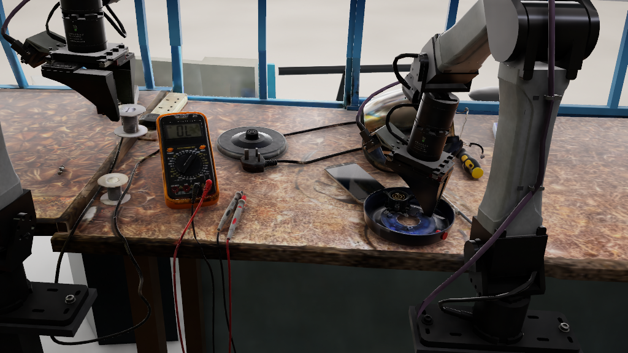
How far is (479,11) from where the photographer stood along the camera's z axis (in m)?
0.674

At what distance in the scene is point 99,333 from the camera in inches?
83.29

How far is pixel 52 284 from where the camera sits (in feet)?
2.452

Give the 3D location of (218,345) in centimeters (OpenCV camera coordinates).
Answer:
(-30.6, 54.5, 178.0)

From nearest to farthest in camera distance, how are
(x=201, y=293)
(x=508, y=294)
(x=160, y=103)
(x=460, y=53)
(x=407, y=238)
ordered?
(x=508, y=294)
(x=460, y=53)
(x=407, y=238)
(x=160, y=103)
(x=201, y=293)

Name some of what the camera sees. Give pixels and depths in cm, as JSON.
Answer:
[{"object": "black cord", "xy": [122, 196], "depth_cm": 95.3}, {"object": "white solder spool", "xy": [128, 114], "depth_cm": 85.4}, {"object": "black bar", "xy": [334, 70], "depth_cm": 184.5}, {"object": "black kettle base connector", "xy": [400, 198], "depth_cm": 95.4}, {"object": "smartphone", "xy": [340, 174], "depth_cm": 107.0}]

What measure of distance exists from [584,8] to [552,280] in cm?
121.8

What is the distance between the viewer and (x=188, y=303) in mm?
1634

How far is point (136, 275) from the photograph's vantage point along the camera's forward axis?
113.0 cm

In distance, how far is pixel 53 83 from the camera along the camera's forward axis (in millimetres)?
1835

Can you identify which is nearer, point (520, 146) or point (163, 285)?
point (520, 146)

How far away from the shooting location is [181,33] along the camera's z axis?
52.12 inches

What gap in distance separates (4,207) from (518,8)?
0.615 m

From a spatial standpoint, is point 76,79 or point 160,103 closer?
point 76,79

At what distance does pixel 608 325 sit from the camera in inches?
66.33

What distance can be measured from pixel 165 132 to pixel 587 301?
4.390 feet

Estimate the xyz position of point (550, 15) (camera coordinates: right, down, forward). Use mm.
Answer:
(234, -159, 548)

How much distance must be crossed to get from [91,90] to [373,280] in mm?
1054
